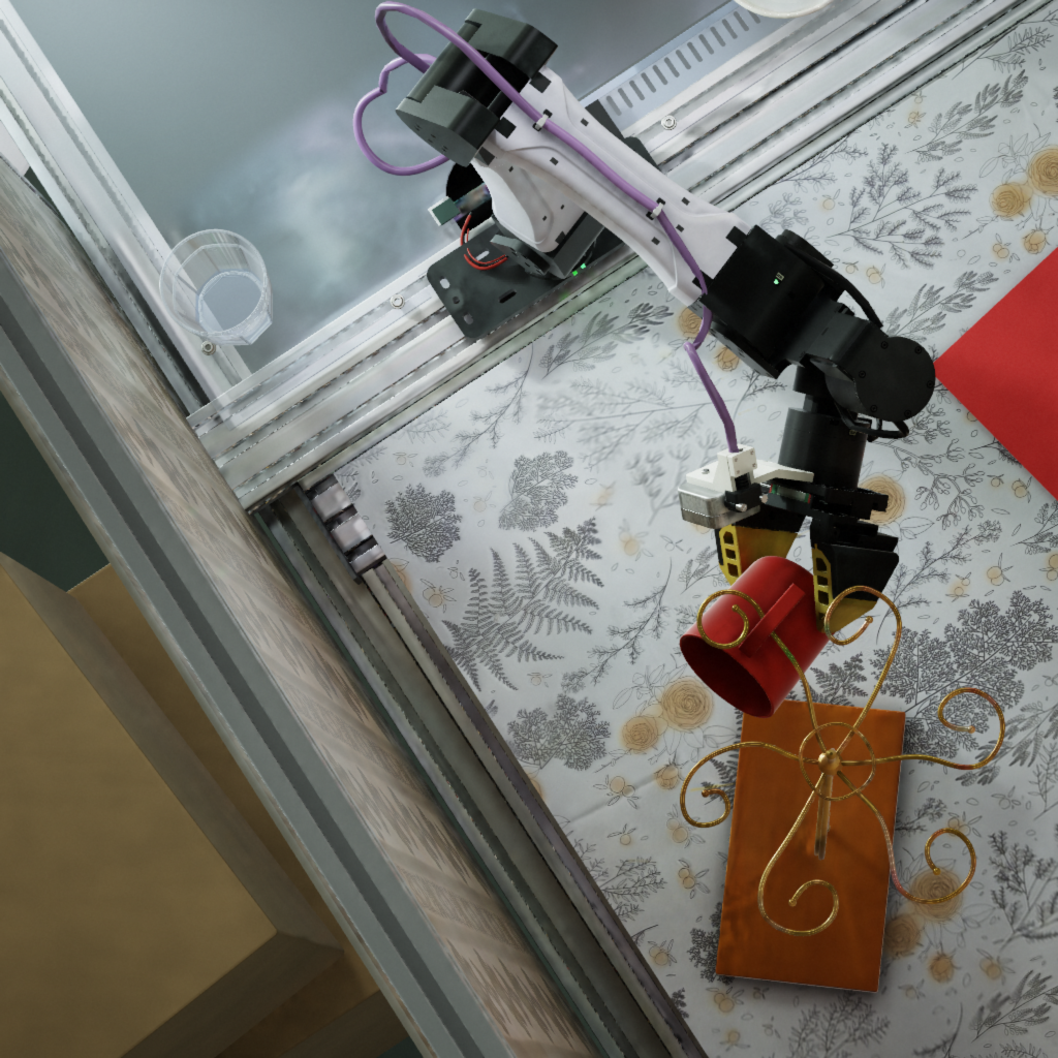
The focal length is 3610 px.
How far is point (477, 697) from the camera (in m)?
2.802
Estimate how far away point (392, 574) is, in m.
2.838
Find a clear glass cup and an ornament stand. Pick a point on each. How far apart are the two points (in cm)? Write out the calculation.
Clear glass cup: at (198, 291), depth ≈ 286.1 cm
Ornament stand: at (836, 902), depth ≈ 237.7 cm
Difference across the image ≈ 63.6 cm
Depth difference = 286.1 - 237.7 = 48.4 cm
Distance = √(difference across the image² + depth difference²) = √(63.6² + 48.4²) = 79.9 cm
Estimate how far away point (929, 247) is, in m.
2.821
